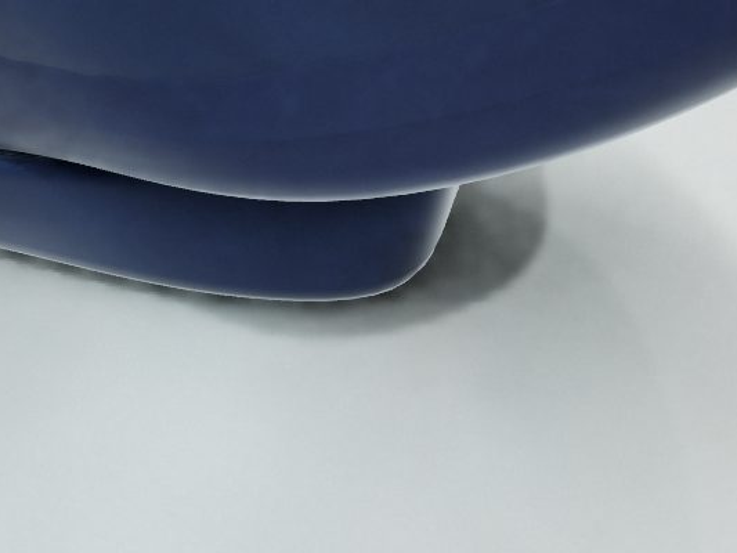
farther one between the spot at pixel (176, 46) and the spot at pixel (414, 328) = spot at pixel (414, 328)
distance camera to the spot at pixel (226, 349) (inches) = 3.0
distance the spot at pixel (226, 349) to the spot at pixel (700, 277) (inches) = 4.9
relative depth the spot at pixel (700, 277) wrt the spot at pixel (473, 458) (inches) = 1.3
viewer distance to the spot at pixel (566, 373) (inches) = 3.0
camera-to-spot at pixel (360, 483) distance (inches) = 2.4
